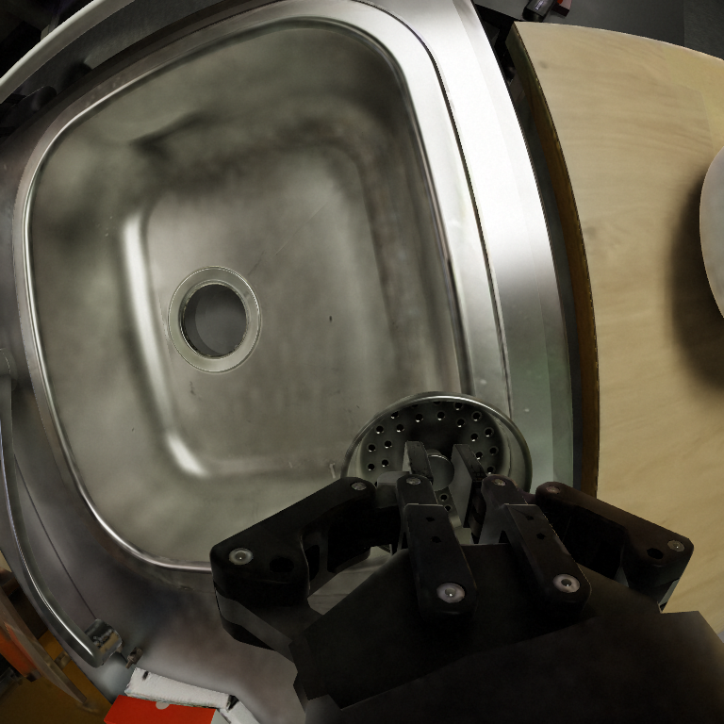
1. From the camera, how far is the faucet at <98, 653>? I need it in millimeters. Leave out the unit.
139
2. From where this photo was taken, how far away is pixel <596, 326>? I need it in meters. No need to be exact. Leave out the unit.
0.20
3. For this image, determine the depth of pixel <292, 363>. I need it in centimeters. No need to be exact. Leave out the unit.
38
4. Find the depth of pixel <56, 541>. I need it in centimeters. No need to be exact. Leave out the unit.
30
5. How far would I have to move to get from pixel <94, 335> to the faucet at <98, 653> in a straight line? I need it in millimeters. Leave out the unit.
301
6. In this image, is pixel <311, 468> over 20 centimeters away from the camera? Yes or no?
Yes.
